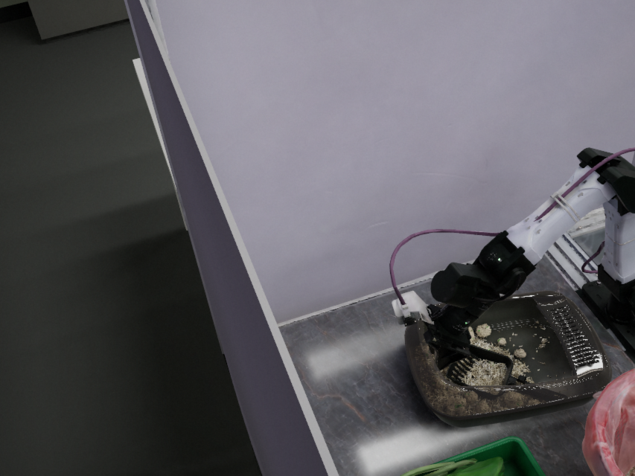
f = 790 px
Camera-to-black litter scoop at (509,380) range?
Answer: About 151 cm.
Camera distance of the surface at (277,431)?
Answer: About 70 cm.
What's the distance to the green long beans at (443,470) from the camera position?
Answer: About 133 cm.
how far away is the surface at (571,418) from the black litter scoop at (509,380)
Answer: About 13 cm.
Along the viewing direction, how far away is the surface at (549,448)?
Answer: About 143 cm.
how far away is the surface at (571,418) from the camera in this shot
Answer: About 148 cm.
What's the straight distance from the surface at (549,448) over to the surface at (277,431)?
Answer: About 89 cm.
